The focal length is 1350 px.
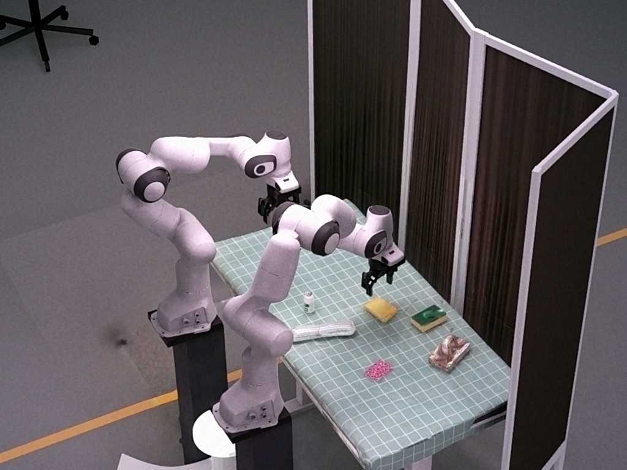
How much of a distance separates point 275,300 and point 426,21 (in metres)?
1.219

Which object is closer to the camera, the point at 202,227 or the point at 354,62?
the point at 202,227

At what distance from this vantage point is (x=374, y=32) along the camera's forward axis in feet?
15.867

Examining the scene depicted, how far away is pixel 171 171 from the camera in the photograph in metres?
4.146

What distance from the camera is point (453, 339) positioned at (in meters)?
4.453

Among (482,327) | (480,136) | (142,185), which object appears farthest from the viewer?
(482,327)

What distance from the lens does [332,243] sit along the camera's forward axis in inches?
154.84

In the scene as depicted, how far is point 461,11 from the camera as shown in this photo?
4241 mm

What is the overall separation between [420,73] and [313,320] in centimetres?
94.9

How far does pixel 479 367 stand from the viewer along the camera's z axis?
14.377 feet

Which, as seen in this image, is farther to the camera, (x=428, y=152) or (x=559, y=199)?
(x=428, y=152)

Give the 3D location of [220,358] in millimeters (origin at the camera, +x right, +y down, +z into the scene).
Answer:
(-320, 428, 4657)

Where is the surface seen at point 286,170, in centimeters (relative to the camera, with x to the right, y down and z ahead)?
(-8.8, -21.0, 438.0)

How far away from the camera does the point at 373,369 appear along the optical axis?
4382mm

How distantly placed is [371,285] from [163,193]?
817mm

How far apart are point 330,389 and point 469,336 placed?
0.524m

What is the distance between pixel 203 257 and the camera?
4286 millimetres
